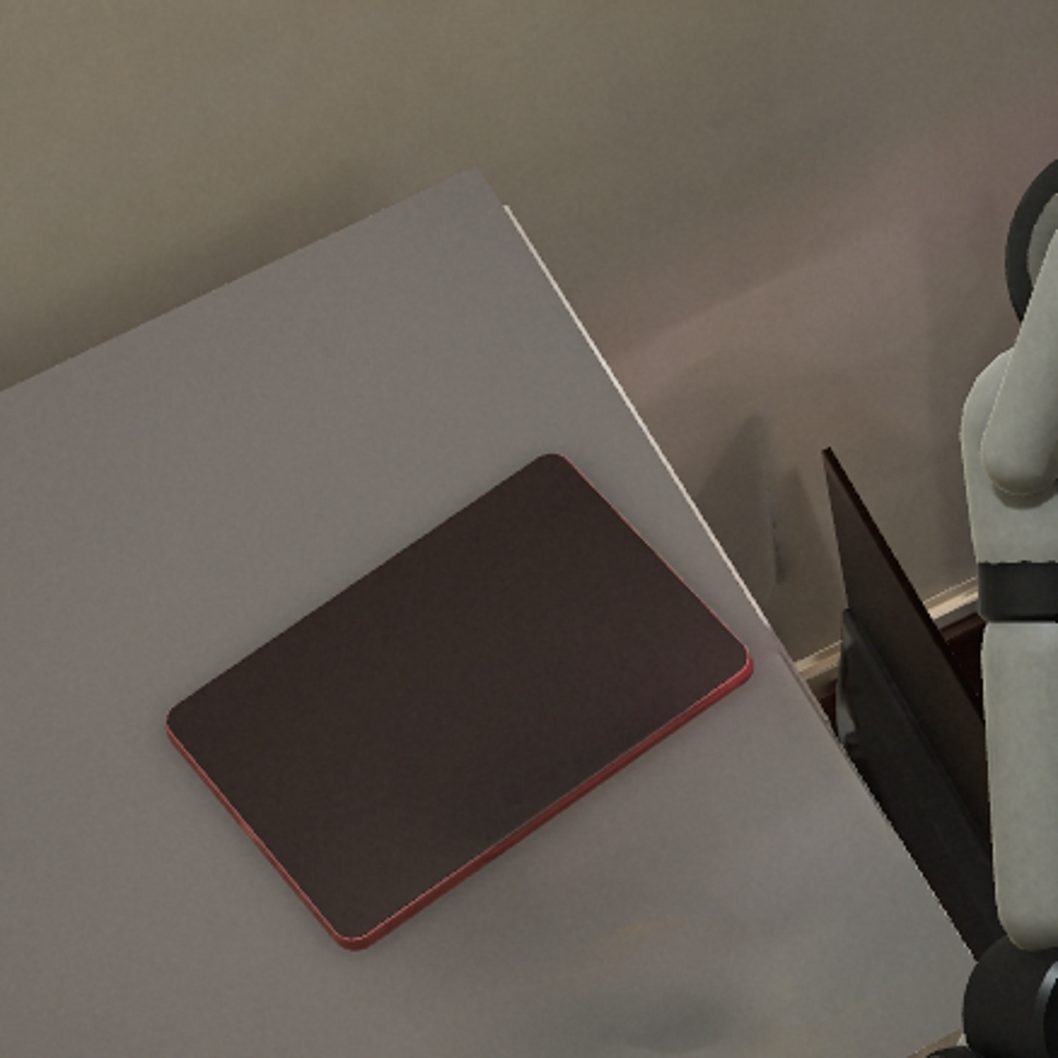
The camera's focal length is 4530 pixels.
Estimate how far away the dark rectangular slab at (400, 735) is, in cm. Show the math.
True span: about 25.1 cm
Edges: (252, 840), (659, 554)
Span in the image = sqrt((659 - 252)^2 + (840 - 554)^2) = 497 px
Distance = focal length * true span / span in the image = 4530 * 25.1 / 497 = 228.8 cm
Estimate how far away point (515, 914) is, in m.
2.184
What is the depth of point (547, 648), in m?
2.255
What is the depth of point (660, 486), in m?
2.308
